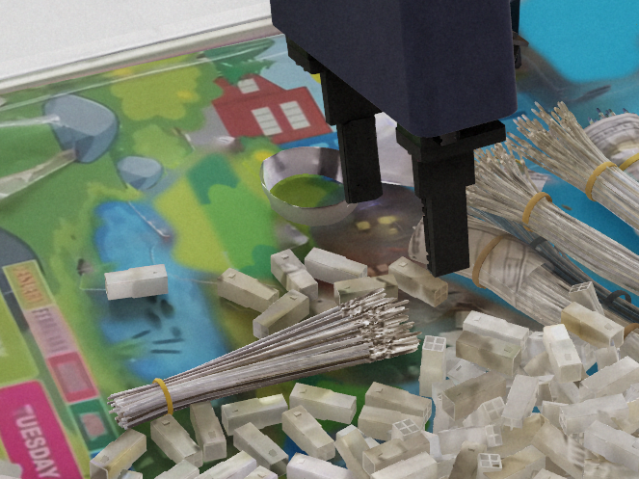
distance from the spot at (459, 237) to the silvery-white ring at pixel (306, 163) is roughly 17 cm
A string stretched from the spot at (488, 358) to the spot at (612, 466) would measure 9 cm.
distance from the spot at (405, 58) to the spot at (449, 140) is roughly 4 cm
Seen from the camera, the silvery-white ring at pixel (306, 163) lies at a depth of 171 cm.
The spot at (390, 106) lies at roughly 152 cm from the camera.
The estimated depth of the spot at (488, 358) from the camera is 158 cm.
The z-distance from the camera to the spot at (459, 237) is 156 cm.
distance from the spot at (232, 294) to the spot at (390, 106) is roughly 16 cm
